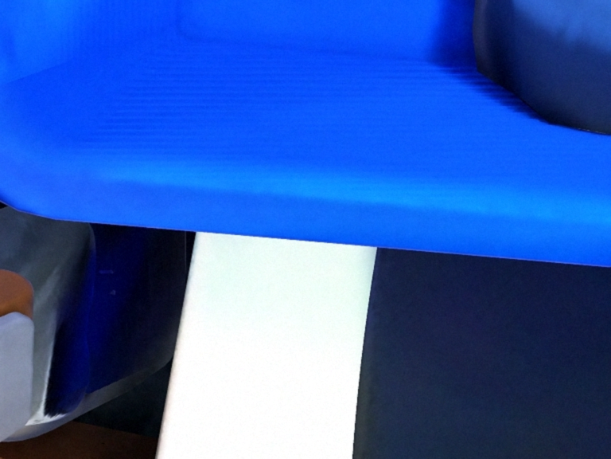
1. I want to know how far pixel x=161, y=60 is from the camera. Answer in a sentence.
The depth is 287 millimeters.
2. What distance is pixel x=309, y=127 from the camera at? Answer in a sentence.
Its depth is about 222 millimeters.
3. How far does pixel x=138, y=444 lie from the point of view of this shot? Tell me briefly.
782 millimeters.
4. Of pixel x=383, y=442 and pixel x=171, y=174, which one is farther from the camera? Tell me briefly.
Pixel x=383, y=442, by depth.
